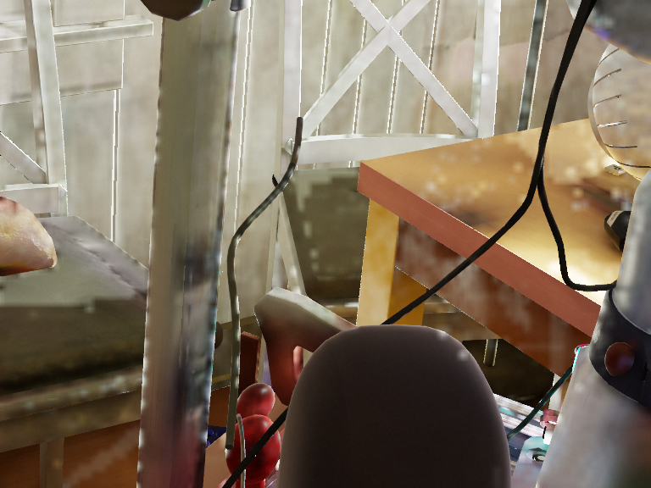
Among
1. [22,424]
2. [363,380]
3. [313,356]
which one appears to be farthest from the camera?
[22,424]

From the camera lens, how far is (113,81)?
2.08 metres

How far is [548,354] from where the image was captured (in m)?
1.35

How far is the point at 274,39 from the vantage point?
7.389ft

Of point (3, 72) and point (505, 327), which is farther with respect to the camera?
point (3, 72)

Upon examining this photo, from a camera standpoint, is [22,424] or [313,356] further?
[22,424]

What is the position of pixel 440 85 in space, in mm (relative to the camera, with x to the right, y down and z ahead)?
(183, -252, 2191)

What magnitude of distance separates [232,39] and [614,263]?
74.3 cm

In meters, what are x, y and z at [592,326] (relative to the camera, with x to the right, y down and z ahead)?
(0.247, 0.076, 1.271)

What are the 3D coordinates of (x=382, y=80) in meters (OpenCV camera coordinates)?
(0.101, -0.288, 2.428)

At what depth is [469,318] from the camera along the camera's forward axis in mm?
1903

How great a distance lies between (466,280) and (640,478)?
2.195ft

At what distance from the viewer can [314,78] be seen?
91.91 inches

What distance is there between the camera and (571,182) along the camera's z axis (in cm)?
152.3

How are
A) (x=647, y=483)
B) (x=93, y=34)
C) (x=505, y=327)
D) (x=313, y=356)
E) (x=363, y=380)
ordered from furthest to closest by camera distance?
(x=93, y=34)
(x=505, y=327)
(x=647, y=483)
(x=313, y=356)
(x=363, y=380)

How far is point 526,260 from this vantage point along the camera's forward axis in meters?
1.33

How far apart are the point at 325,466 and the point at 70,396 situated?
39.24 inches

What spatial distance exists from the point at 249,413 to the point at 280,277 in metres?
1.40

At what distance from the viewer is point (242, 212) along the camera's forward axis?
93.04 inches

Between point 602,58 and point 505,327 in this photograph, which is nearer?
point 505,327

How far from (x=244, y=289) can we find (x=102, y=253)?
2.138ft

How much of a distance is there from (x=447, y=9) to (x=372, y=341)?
1.85 meters

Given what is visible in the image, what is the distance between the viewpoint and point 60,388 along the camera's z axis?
1.58 metres
